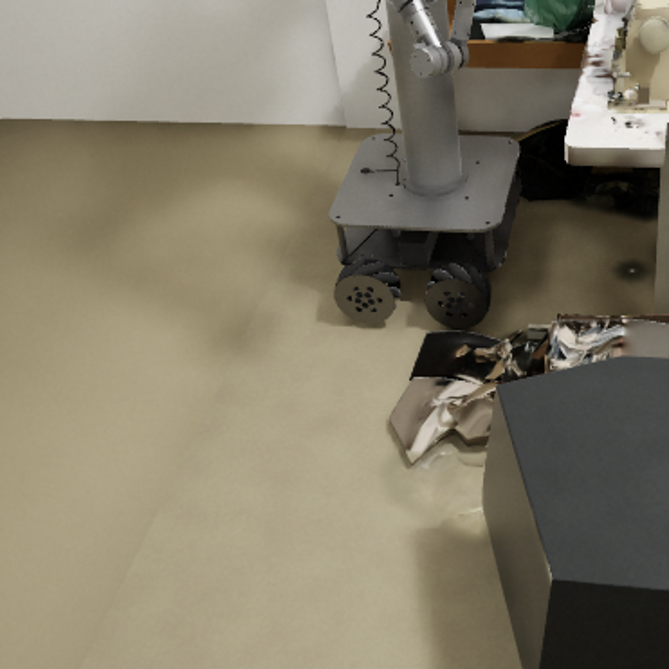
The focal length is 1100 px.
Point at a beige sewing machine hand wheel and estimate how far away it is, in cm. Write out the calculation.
Position in the image: (657, 42)
Opposite edges: (655, 16), (655, 53)
Size in pixels = 53 - 16 = 37 px
Real size ≈ 7.8 cm
Distance from the camera = focal length · real size / size in pixels = 1100 · 7.8 / 37 = 231.9 cm
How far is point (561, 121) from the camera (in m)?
3.540
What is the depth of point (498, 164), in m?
3.197
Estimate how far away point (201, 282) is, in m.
3.384
